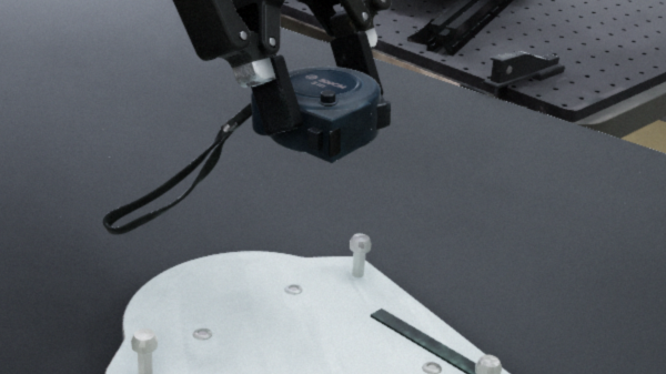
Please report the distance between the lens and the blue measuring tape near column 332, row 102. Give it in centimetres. Around 50.0 cm.
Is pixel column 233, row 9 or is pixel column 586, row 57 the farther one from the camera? My answer is pixel column 586, row 57.
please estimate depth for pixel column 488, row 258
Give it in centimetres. 68.9 cm, roughly.
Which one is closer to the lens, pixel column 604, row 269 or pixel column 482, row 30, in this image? The closer one is pixel column 604, row 269.
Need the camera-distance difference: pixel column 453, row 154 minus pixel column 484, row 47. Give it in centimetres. -25.3 cm.
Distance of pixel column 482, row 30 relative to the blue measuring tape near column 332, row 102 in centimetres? ~68.1 cm
